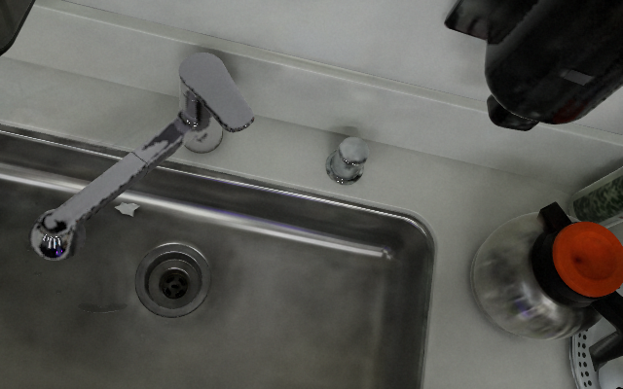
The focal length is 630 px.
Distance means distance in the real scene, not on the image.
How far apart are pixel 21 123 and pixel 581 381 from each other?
830 mm

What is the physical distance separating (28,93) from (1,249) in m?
0.239

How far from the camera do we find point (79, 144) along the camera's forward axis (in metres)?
0.868

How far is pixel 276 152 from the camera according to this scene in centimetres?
90.0

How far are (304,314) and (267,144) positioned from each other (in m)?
0.274

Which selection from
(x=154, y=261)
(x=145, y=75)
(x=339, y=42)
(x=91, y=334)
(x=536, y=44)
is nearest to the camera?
(x=536, y=44)

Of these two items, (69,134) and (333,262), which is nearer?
(69,134)

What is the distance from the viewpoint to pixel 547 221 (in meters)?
0.752

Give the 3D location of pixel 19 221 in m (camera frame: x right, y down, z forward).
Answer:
(-0.440, 0.040, 0.944)

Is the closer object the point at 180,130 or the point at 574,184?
the point at 180,130

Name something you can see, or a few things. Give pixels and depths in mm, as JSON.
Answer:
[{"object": "steel coffee pot", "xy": [541, 296], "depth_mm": 758}]

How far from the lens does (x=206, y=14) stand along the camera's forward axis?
2.384 feet

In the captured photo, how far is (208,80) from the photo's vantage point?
0.713 metres

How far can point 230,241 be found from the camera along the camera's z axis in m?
0.992

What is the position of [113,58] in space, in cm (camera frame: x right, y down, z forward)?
(-26.2, -18.0, 82.8)

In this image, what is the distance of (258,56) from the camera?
77.0cm

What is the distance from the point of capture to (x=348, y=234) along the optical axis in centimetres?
100.2

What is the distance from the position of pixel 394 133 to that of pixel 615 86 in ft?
1.301
